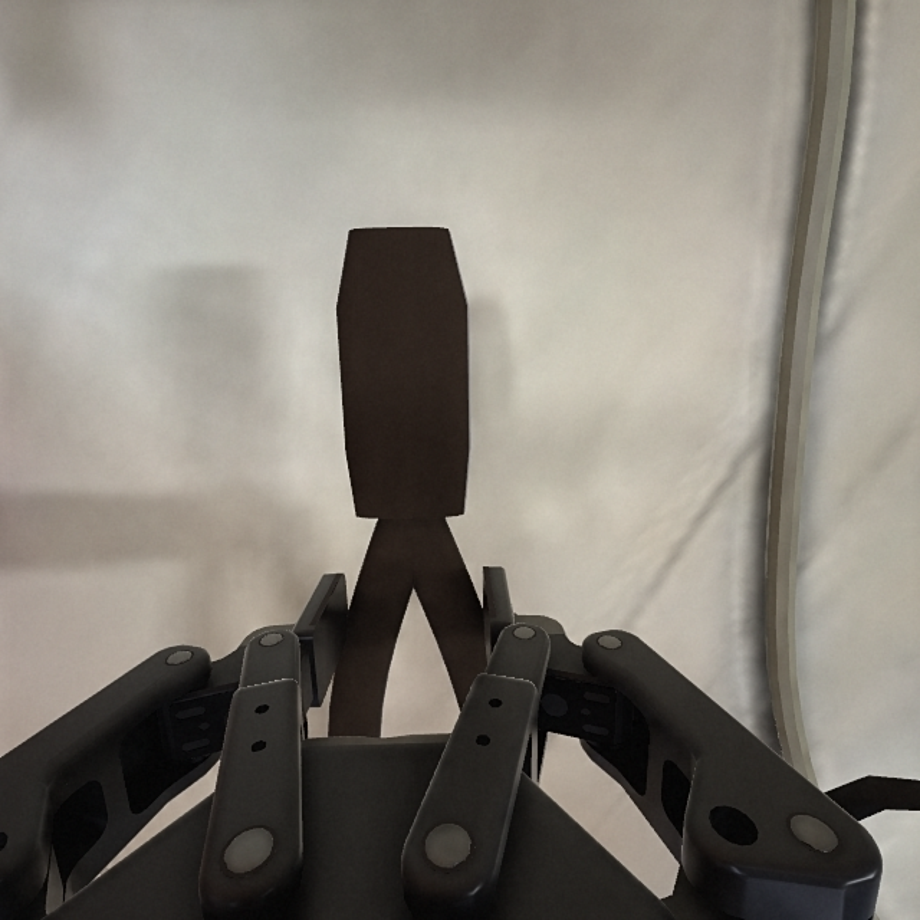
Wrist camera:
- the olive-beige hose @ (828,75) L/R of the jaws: right
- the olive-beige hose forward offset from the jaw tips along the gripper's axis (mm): 59
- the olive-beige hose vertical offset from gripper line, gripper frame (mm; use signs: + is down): -179
